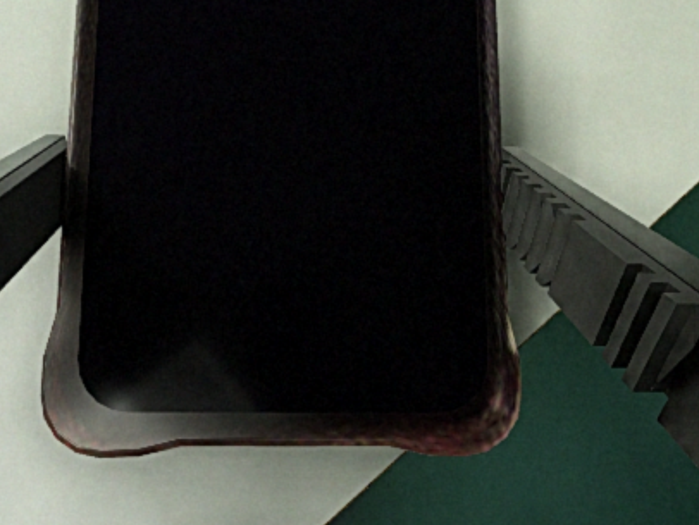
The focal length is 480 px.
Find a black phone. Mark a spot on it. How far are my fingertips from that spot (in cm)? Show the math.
Where the fingertips would meet: pixel (286, 172), depth: about 9.6 cm
Black phone: pixel (305, 100), depth: about 8.7 cm
Forward = object depth - fingertip depth = 8.7 - 9.6 = -0.9 cm
Right of the fingertips: about 0.4 cm
Down from the fingertips: about -1.1 cm
Distance = sqrt(forward^2 + right^2 + down^2) = sqrt((-0.9)^2 + 0.4^2 + (-1.1)^2) = 1.5 cm
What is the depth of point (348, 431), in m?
0.081
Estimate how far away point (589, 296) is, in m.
0.062
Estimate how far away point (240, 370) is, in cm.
8.1
